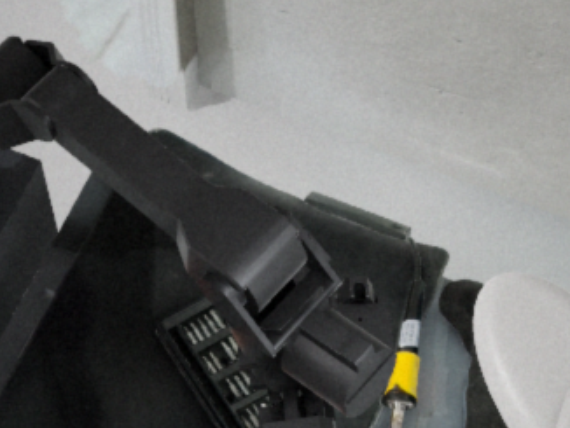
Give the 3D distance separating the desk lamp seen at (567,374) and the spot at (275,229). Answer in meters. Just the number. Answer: 0.39
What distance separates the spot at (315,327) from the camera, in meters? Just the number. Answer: 1.24
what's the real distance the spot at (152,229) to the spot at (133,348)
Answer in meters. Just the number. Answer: 0.12
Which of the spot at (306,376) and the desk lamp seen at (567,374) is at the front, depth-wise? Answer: desk lamp seen at (567,374)
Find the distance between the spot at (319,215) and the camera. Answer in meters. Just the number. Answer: 1.69
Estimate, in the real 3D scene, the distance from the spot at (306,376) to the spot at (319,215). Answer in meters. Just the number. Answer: 0.45
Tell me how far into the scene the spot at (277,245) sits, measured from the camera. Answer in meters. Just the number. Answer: 1.22
